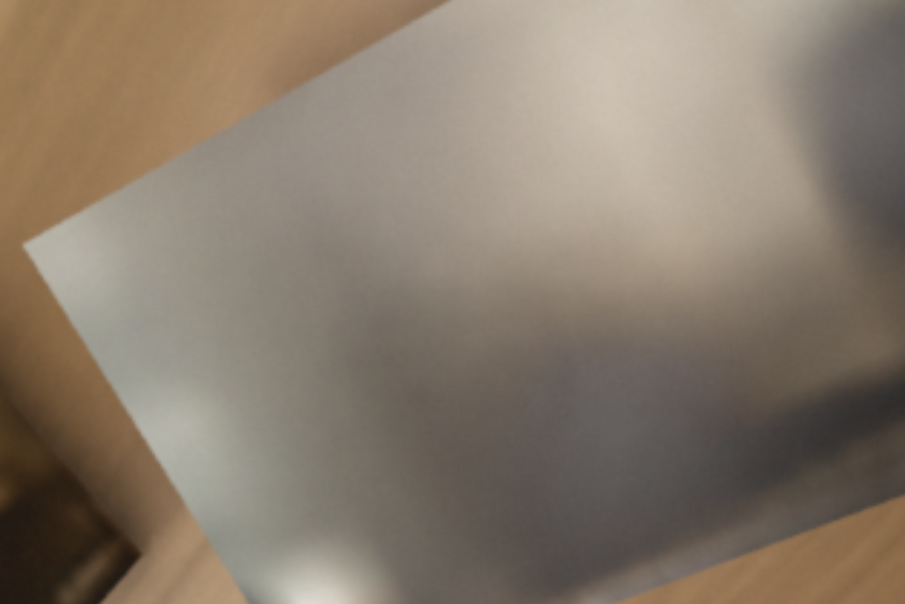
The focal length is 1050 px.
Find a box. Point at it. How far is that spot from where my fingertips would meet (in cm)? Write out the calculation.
Where the fingertips would meet: pixel (516, 532), depth ≈ 11.6 cm
Box: pixel (616, 320), depth ≈ 15.7 cm
Ahead = object depth - fingertip depth = 15.7 - 11.6 = 4.1 cm
Right of the fingertips ≈ 1.4 cm
Down from the fingertips ≈ -2.0 cm
Total distance = √(ahead² + right² + down²) = √(4.1² + 1.4² + (-2.0)²) = 4.8 cm
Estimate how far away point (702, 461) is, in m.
0.160
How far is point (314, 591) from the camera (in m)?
0.179
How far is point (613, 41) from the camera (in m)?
0.145
